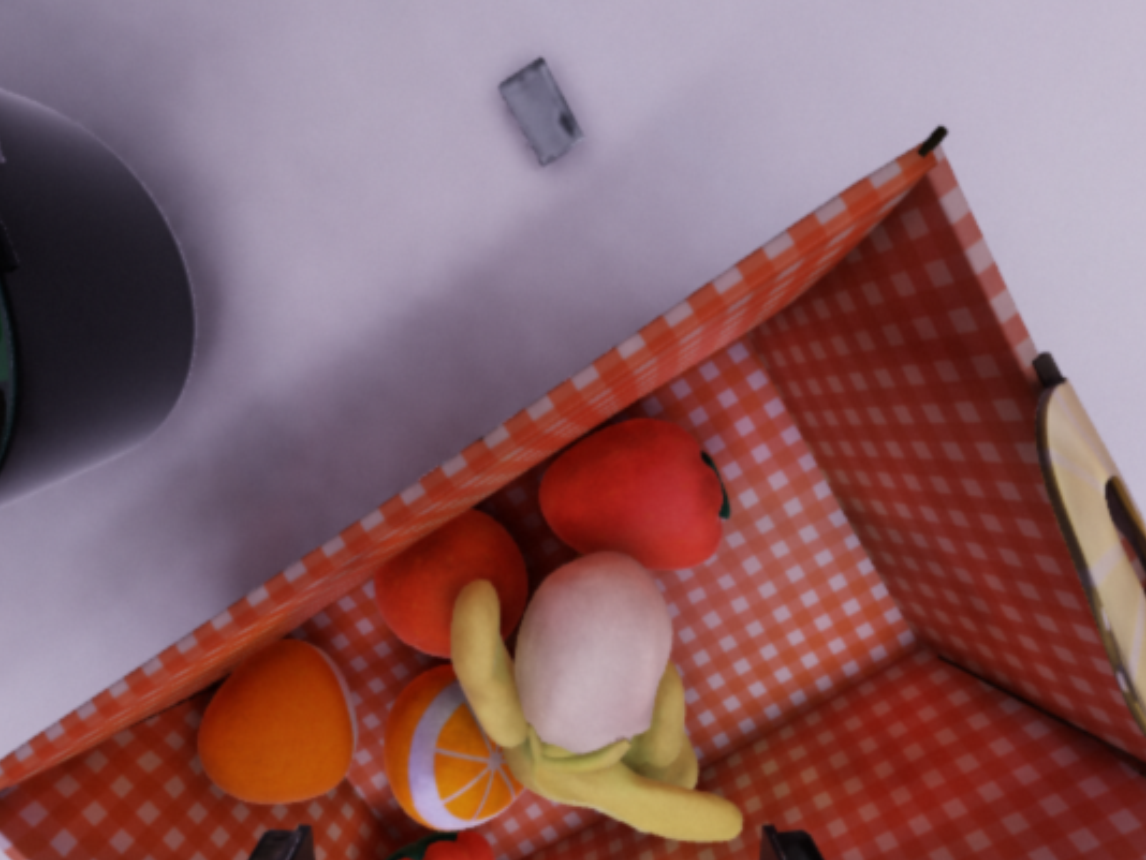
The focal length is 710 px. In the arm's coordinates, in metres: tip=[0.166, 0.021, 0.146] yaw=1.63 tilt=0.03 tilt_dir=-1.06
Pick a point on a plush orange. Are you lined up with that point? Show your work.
Plush orange: pixel (303, 738)
Where the gripper would land: (545, 665)
Error right in the image ≈ -0.073 m
Error up in the image ≈ -0.034 m
Image right, in the arm's axes = (cos(yaw), sin(yaw)) = (cos(1.63), sin(1.63)) = (-0.059, 0.998)
Image up, in the arm's axes = (-sin(yaw), cos(yaw)) = (-0.998, -0.059)
Move = error right × image right + error up × image up = -0.073 × (-0.059, 0.998) + (-0.034) × (-0.998, -0.059) = (0.038, -0.071) m
Goal = tip + move = (0.166, 0.021) + (0.038, -0.071) = (0.204, -0.050) m
Length of the move = √(0.038² + (-0.071)²) = 0.081 m
Lined up (within 0.02 m)? 0.081 ≥ 0.02, so no
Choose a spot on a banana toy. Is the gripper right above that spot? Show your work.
Banana toy: pixel (593, 629)
Where the gripper would land: (545, 665)
Error right in the image ≈ 0.012 m
Error up in the image ≈ 0.013 m
Image right, in the arm's axes = (cos(yaw), sin(yaw)) = (cos(1.63), sin(1.63)) = (-0.059, 0.998)
Image up, in the arm's axes = (-sin(yaw), cos(yaw)) = (-0.998, -0.059)
Move = error right × image right + error up × image up = 0.012 × (-0.059, 0.998) + 0.013 × (-0.998, -0.059) = (-0.014, 0.011) m
Goal = tip + move = (0.166, 0.021) + (-0.014, 0.011) = (0.152, 0.032) m
Length of the move = √((-0.014)² + 0.011²) = 0.018 m
Lined up (within 0.02 m)? 0.018 < 0.02, so yes
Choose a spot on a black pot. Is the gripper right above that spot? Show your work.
Black pot: pixel (119, 271)
Where the gripper would land: (545, 665)
Error right in the image ≈ -0.108 m
Error up in the image ≈ 0.098 m
Image right, in the arm's axes = (cos(yaw), sin(yaw)) = (cos(1.63), sin(1.63)) = (-0.059, 0.998)
Image up, in the arm's axes = (-sin(yaw), cos(yaw)) = (-0.998, -0.059)
Move = error right × image right + error up × image up = -0.108 × (-0.059, 0.998) + 0.098 × (-0.998, -0.059) = (-0.091, -0.114) m
Goal = tip + move = (0.166, 0.021) + (-0.091, -0.114) = (0.075, -0.093) m
Length of the move = √((-0.091)² + (-0.114)²) = 0.146 m
Lined up (within 0.02 m)? 0.146 ≥ 0.02, so no
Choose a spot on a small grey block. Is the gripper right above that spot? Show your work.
Small grey block: pixel (552, 127)
Where the gripper would land: (545, 665)
Error right in the image ≈ -0.001 m
Error up in the image ≈ 0.142 m
Image right, in the arm's axes = (cos(yaw), sin(yaw)) = (cos(1.63), sin(1.63)) = (-0.059, 0.998)
Image up, in the arm's axes = (-sin(yaw), cos(yaw)) = (-0.998, -0.059)
Move = error right × image right + error up × image up = -0.001 × (-0.059, 0.998) + 0.142 × (-0.998, -0.059) = (-0.142, -0.009) m
Goal = tip + move = (0.166, 0.021) + (-0.142, -0.009) = (0.024, 0.012) m
Length of the move = √((-0.142)² + (-0.009)²) = 0.142 m
Lined up (within 0.02 m)? 0.142 ≥ 0.02, so no
